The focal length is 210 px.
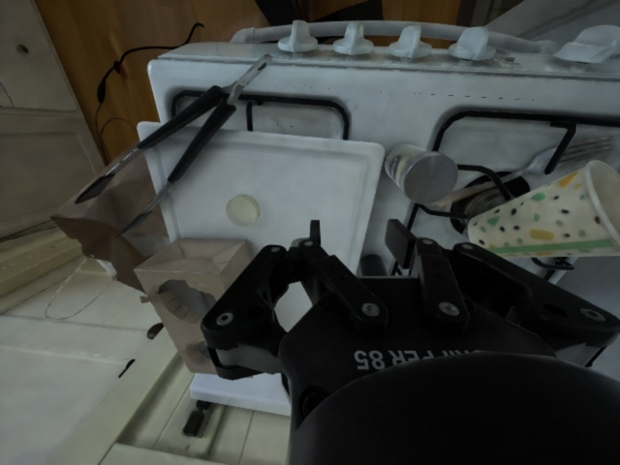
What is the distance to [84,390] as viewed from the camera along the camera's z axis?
1.845ft

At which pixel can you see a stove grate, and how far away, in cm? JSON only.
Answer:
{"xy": [561, 149], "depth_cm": 21.2}

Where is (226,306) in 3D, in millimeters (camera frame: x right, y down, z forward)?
(-31, 27, 75)

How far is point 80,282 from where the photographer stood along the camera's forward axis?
0.94 metres

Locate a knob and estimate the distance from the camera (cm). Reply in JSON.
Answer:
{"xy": [583, 49], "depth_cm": 22.5}

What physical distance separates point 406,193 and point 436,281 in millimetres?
127

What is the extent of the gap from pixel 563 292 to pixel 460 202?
0.27 metres

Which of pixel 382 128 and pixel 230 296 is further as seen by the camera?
pixel 382 128

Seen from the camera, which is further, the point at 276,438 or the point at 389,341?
the point at 276,438

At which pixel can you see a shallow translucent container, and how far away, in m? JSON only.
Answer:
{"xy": [246, 210], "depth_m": 0.273}

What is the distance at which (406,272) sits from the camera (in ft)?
1.21

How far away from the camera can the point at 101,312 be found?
31.22 inches

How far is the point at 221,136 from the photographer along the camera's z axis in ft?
0.76

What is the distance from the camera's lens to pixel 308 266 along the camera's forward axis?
105 millimetres

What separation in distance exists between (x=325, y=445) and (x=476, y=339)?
0.06m

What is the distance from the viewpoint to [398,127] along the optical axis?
0.24 m

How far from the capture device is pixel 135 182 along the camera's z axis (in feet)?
1.50

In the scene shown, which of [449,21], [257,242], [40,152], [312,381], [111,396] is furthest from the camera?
[40,152]

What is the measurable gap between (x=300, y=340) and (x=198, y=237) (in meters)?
0.29

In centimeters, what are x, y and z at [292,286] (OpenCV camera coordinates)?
(-2.9, 8.6, 32.8)
